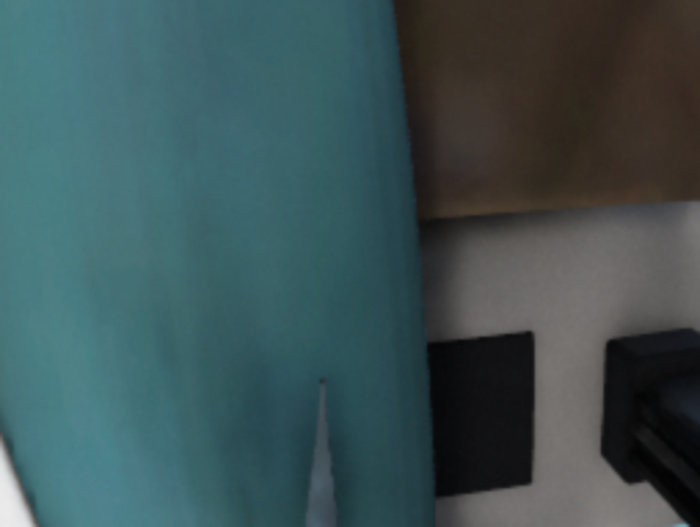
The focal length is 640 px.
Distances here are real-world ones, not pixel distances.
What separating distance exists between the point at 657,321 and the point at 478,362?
0.235m

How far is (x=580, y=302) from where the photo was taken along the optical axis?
71.2 cm

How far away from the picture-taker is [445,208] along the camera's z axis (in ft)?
1.339

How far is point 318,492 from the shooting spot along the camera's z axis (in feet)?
0.483

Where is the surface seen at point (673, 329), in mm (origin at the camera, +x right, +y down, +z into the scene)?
(399, 78, 719)

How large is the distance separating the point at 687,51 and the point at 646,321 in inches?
16.21

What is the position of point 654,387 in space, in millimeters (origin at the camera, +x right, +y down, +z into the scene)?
(329, 130, 630)

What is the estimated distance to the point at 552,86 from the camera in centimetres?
39.6

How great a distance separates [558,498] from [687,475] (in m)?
0.256

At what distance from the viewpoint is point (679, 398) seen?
0.592 m

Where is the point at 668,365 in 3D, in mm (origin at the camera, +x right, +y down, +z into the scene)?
(351, 108, 641)

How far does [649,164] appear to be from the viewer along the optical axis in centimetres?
40.7

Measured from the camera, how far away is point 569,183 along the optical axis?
1.337 feet

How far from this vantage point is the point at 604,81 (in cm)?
39.6

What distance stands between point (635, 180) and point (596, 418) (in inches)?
16.76

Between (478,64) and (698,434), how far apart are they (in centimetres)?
40.1

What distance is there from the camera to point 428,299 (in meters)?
0.703

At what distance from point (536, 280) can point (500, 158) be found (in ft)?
1.093
